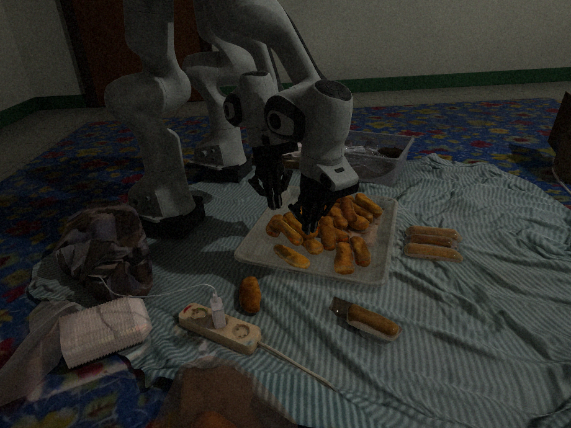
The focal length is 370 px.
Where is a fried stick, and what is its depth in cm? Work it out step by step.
Location: (382, 329)
Edge pixels: (330, 303), (396, 339)
Apparent size = sqrt((396 - 330)^2 + (339 - 303)^2) = 75 px
Physical size: about 14.3 cm
Distance from the camera = focal length * physical size / apparent size = 370 * 14.3 / 75 = 70.5 cm
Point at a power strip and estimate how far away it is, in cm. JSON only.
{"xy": [234, 335], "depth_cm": 72.9}
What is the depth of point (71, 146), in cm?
196.0
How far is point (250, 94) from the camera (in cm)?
89.7
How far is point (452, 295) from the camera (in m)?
0.81
